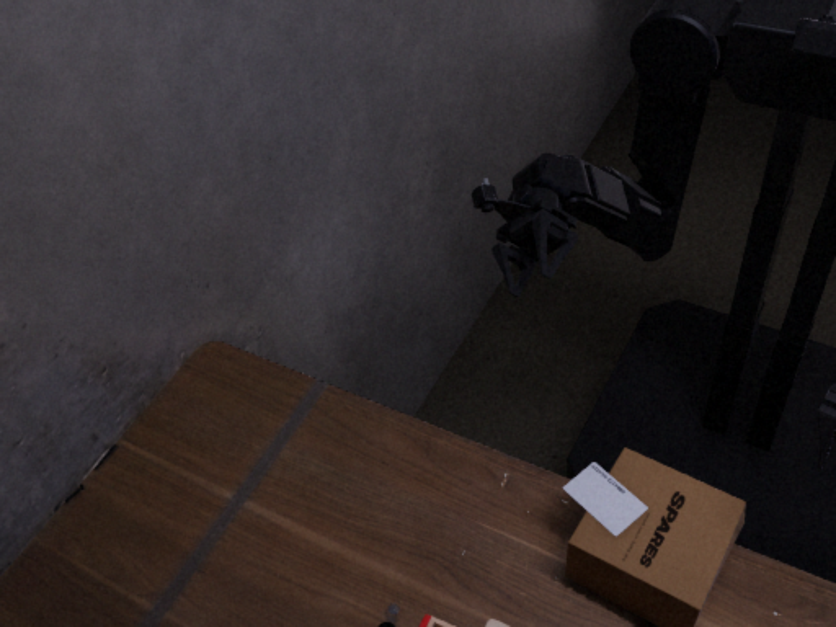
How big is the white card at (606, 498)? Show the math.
Actual size: about 8.6 cm
Edges: (578, 473), (632, 522)
Size in pixels = sqrt((632 - 578)^2 + (522 - 473)^2) = 73 px
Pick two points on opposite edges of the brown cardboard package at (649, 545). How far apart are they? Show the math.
Actual size: about 17.1 cm
Edges: (621, 605), (684, 473)
Size in pixels = sqrt((684 - 621)^2 + (605 - 473)^2) = 146 px
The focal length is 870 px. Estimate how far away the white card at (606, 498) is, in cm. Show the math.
Depth = focal length * actual size / size in pixels = 870 * 8.6 / 73 = 102.5 cm
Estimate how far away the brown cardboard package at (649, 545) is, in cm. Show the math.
Depth = focal length * actual size / size in pixels = 870 * 17.1 / 146 = 101.9 cm
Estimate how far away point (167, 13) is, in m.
1.12
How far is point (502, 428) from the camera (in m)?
2.25
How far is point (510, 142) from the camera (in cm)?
232.5
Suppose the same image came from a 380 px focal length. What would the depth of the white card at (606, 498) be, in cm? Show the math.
Depth = focal length * actual size / size in pixels = 380 * 8.6 / 73 = 44.8 cm
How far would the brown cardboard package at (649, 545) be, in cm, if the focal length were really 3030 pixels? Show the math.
Depth = focal length * actual size / size in pixels = 3030 * 17.1 / 146 = 354.9 cm
